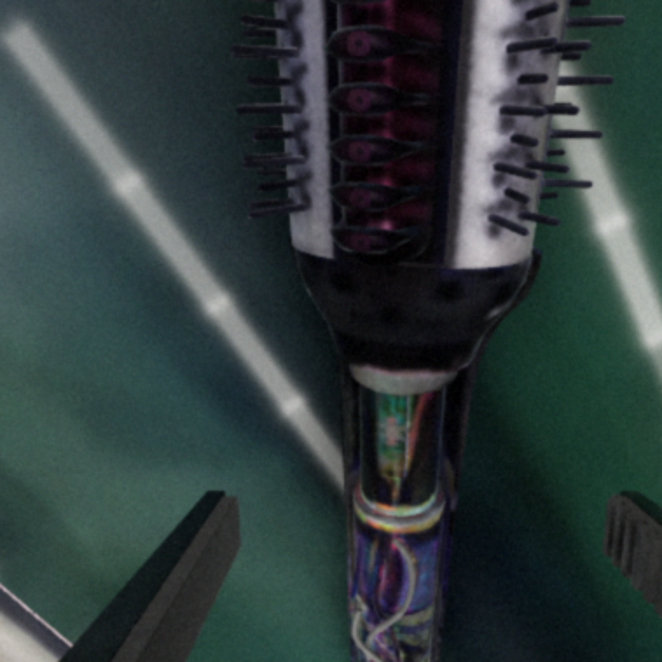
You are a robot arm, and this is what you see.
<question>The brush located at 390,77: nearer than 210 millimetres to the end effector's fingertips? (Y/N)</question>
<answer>Y</answer>
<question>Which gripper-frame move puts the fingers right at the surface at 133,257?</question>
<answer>Left: 95 millimetres, up: 57 millimetres and forward: 96 millimetres</answer>
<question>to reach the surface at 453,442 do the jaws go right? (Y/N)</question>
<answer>Y</answer>
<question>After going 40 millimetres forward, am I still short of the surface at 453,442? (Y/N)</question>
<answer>Y</answer>
